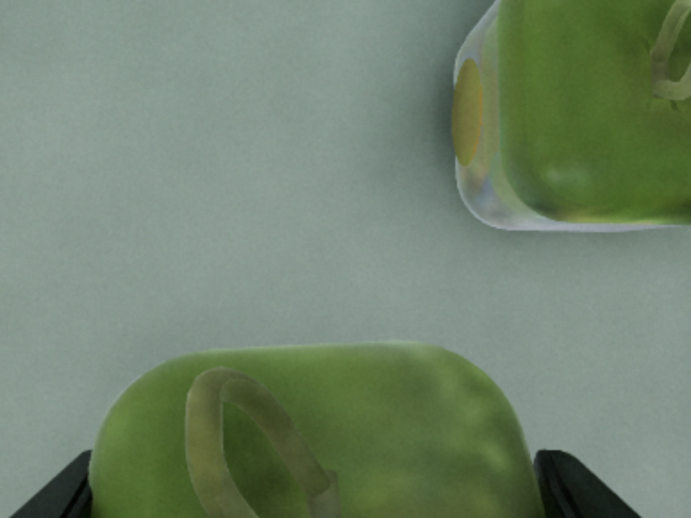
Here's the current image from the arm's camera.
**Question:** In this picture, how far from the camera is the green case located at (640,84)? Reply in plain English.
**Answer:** The green case located at (640,84) has a depth from the camera of 5.6 in.

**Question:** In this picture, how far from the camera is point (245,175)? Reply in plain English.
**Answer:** Point (245,175) has a depth from the camera of 6.8 in.

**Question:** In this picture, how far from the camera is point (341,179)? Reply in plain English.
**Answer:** Point (341,179) has a depth from the camera of 7.0 in.

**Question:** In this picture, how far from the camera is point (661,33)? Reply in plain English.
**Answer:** Point (661,33) has a depth from the camera of 5.4 in.

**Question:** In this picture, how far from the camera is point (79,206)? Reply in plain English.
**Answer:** Point (79,206) has a depth from the camera of 6.6 in.

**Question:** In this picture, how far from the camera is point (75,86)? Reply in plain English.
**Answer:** Point (75,86) has a depth from the camera of 6.6 in.

